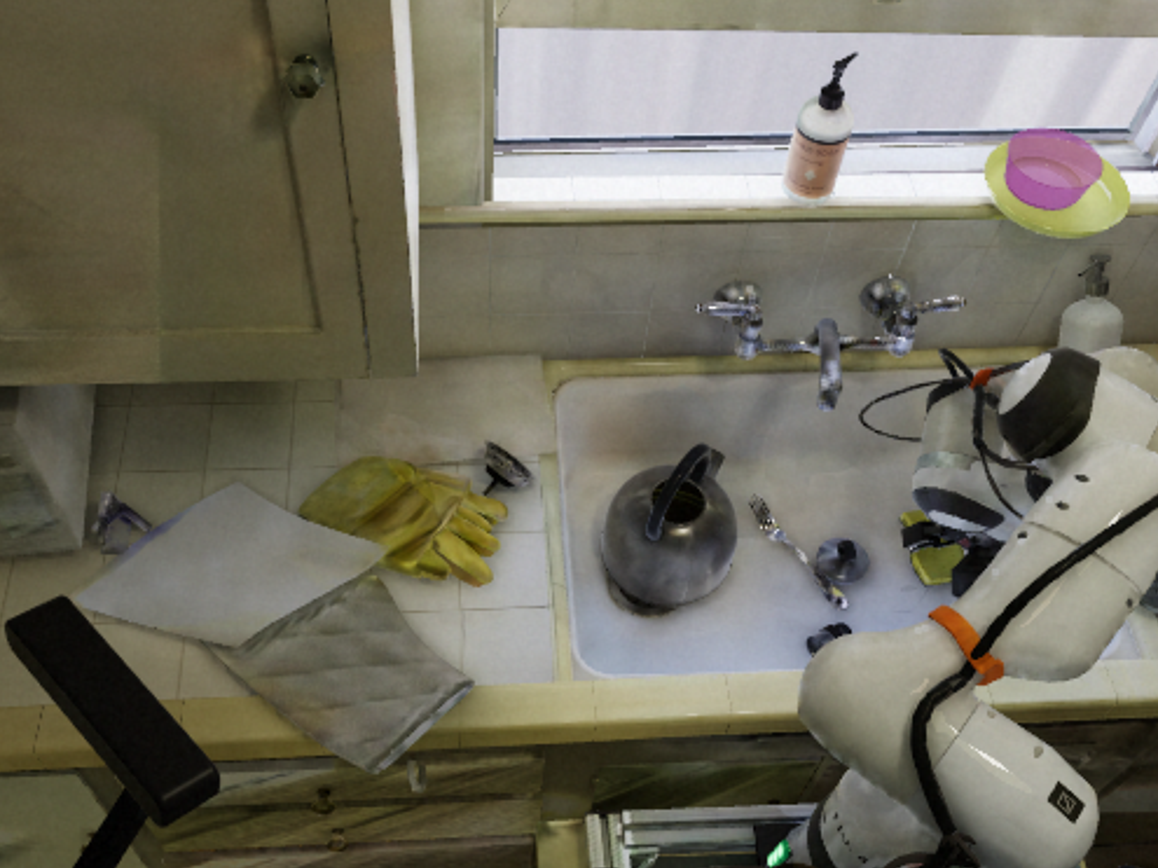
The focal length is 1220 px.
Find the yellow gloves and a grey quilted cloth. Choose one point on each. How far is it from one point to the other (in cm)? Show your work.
Yellow gloves: pixel (459, 520), depth ≈ 152.0 cm
Grey quilted cloth: pixel (370, 667), depth ≈ 141.1 cm
Gap in the image plane ≈ 19.3 cm
Depth gap = 152.0 - 141.1 = 10.9 cm
Distance = √(gap in the image plane² + depth gap²) = √(19.3² + 10.9²) = 22.2 cm
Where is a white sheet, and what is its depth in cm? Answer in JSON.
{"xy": [157, 583], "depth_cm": 147.4}
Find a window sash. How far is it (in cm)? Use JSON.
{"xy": [742, 3], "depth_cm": 134.6}
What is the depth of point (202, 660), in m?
1.435
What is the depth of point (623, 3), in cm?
133.6
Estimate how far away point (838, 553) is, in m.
1.740
